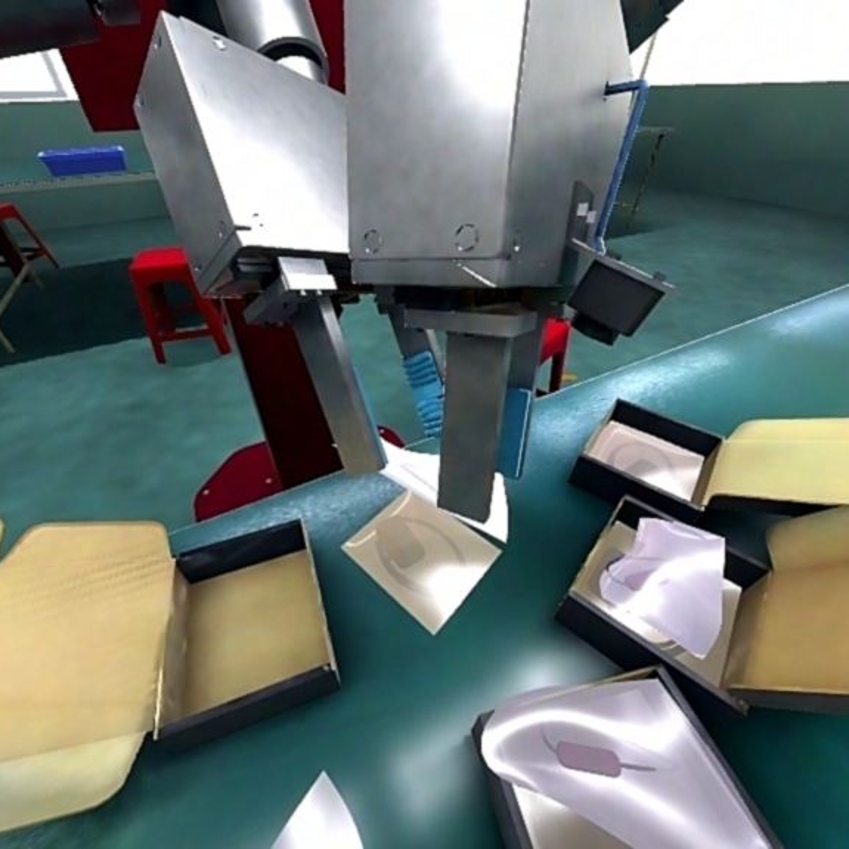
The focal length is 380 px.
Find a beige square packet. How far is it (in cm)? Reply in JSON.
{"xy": [415, 563], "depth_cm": 27.2}
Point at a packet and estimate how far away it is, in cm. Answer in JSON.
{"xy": [645, 765], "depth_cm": 17.0}
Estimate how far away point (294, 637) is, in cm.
24.7
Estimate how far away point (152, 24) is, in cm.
30.8
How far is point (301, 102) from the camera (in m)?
0.166
